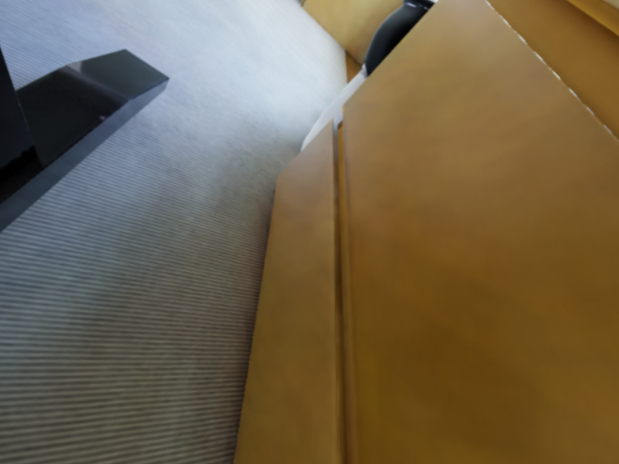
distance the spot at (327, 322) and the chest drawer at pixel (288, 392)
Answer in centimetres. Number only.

9.5

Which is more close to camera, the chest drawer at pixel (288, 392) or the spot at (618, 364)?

spot at (618, 364)

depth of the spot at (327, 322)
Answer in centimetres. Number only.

25.3

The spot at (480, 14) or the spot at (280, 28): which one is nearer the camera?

spot at (480, 14)

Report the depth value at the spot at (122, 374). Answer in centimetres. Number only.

33.8

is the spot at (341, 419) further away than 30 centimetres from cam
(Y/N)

N

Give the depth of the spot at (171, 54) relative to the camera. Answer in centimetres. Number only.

57.0

